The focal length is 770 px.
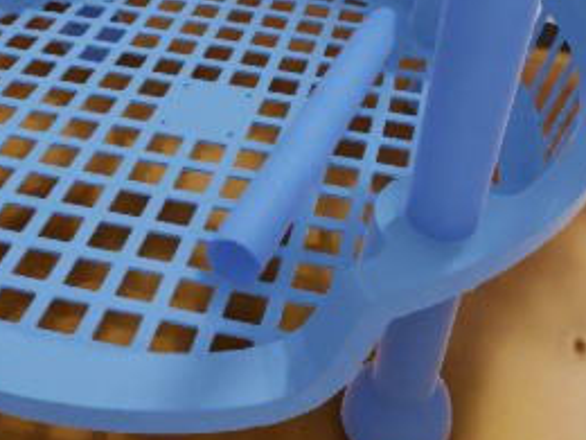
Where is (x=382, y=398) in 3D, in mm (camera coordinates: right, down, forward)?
(31, 61, 269)

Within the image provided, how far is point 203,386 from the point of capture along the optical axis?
0.219 m

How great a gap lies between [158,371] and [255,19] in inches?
9.50

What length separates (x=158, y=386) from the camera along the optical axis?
218 millimetres

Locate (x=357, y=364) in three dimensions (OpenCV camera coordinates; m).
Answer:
(0.018, 0.040, 0.213)

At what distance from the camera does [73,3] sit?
0.413 meters

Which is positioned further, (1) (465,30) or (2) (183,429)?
(2) (183,429)

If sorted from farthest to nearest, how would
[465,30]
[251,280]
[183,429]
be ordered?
[251,280]
[183,429]
[465,30]

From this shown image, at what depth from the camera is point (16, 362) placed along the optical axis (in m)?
0.222

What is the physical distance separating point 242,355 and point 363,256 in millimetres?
46

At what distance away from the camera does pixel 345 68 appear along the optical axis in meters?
0.339

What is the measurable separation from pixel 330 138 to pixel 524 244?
11.3 centimetres

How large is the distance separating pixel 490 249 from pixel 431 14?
20.9cm

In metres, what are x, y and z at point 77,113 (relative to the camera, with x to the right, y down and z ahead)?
(-0.095, -0.047, 0.341)

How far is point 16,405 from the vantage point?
217 mm

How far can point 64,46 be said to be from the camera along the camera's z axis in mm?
458

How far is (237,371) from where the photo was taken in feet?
0.731

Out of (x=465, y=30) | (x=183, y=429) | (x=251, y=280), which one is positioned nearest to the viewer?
(x=465, y=30)

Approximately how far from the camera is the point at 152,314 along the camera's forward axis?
0.859ft

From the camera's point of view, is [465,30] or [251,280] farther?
[251,280]

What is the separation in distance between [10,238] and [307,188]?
0.111 metres

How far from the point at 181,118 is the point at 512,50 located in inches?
7.81
